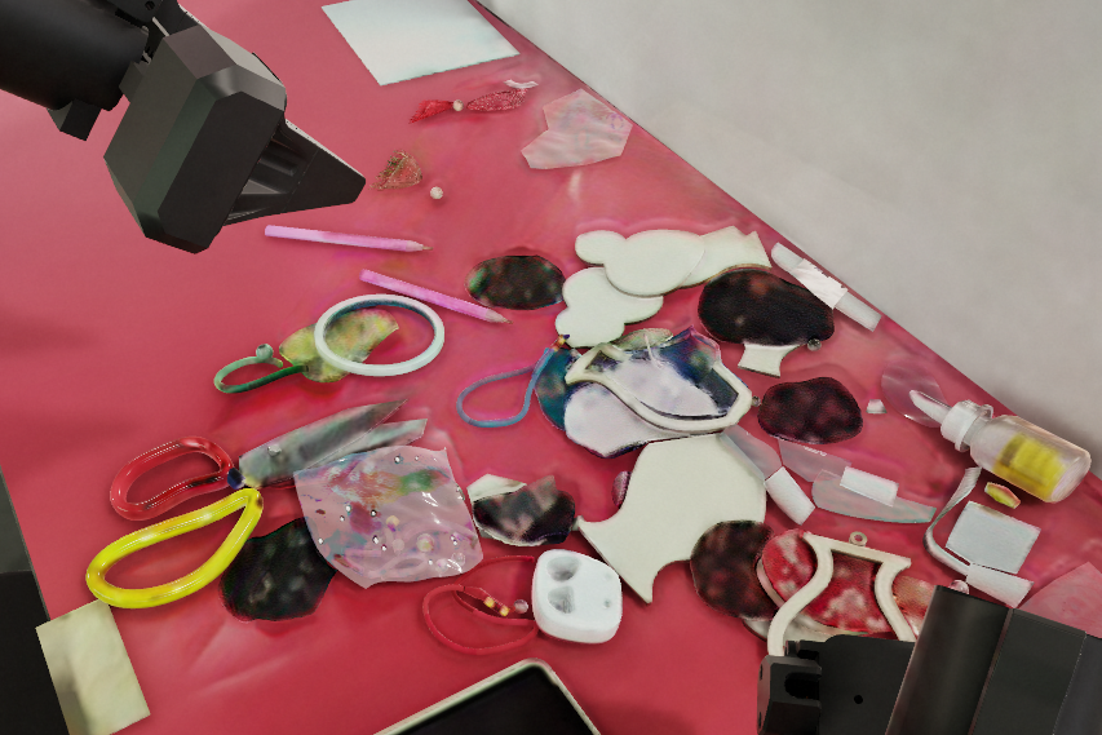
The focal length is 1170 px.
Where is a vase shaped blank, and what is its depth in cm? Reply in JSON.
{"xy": [677, 472], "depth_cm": 72.1}
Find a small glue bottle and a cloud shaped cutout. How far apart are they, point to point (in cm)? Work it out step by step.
Small glue bottle: at (1067, 465), depth ≈ 67.3 cm
Cloud shaped cutout: at (585, 309), depth ≈ 84.8 cm
Offset in the image plane ≈ 27.7 cm
Depth offset = 84.8 − 67.3 = 17.5 cm
Straight-line distance = √(offset in the image plane² + depth offset²) = √(27.7² + 17.5²) = 32.8 cm
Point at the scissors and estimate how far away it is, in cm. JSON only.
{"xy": [278, 466], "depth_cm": 73.7}
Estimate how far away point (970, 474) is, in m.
0.702
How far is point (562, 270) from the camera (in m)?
0.890
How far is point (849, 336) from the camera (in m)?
0.819
